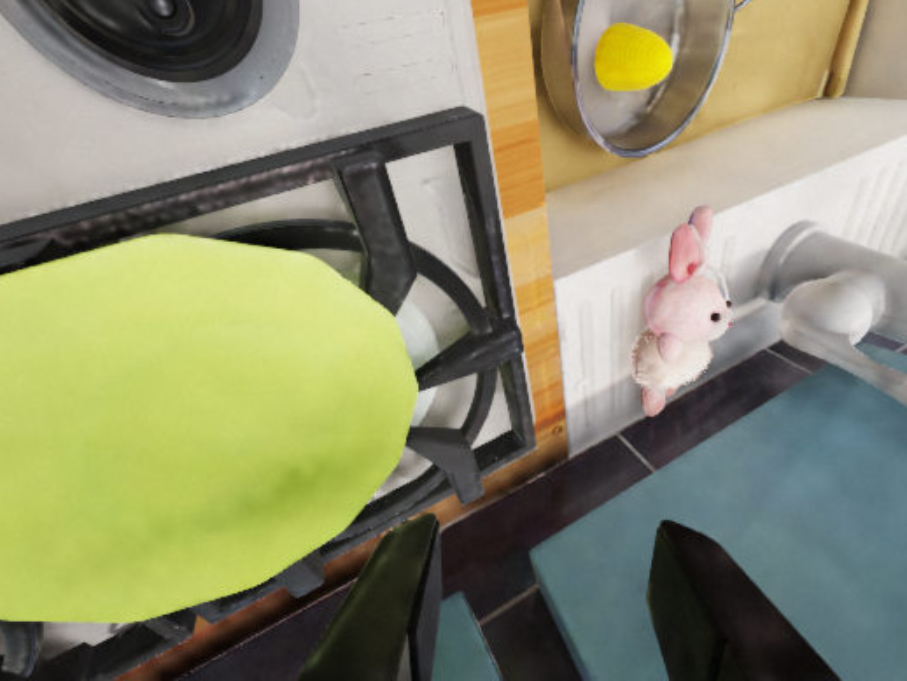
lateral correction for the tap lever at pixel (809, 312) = right
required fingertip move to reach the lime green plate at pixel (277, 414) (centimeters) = left 7 / up 3 / forward 2
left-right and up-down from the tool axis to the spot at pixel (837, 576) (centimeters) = right 10 / down 4
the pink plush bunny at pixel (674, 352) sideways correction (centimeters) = right 7
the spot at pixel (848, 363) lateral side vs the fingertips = right
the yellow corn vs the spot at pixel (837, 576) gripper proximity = spot at pixel (837, 576)
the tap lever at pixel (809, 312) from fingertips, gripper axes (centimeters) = right 13 / up 3 / forward 11
